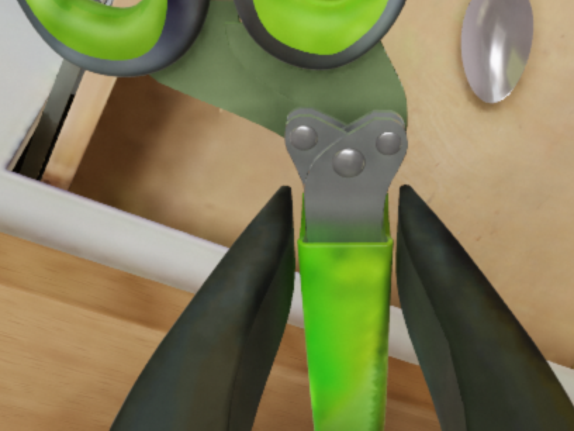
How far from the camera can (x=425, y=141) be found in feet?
1.374

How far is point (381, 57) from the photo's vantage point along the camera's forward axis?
0.125 meters

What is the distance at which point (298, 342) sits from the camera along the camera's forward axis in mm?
255

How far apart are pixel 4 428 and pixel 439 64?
290mm

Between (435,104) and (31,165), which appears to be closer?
(31,165)

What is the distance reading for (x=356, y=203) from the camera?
13.5 cm

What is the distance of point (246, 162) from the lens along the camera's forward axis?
1.378ft

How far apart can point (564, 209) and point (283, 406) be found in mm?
294

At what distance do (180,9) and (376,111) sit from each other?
41mm

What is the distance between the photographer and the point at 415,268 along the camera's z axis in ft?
0.417

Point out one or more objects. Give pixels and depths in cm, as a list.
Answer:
- silver spoon (505,4): 36.7 cm

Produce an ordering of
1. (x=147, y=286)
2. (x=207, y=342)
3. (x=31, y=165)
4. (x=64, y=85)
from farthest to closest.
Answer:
(x=31, y=165) > (x=64, y=85) > (x=147, y=286) > (x=207, y=342)

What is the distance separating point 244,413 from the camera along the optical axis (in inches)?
4.54

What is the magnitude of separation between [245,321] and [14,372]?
145 millimetres

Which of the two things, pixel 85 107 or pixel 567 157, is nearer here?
pixel 85 107

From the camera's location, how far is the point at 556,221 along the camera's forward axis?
46.1 centimetres

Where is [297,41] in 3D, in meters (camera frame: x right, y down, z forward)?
(0.002, -0.032, 0.120)

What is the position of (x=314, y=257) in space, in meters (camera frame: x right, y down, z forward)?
(0.006, 0.008, 0.137)
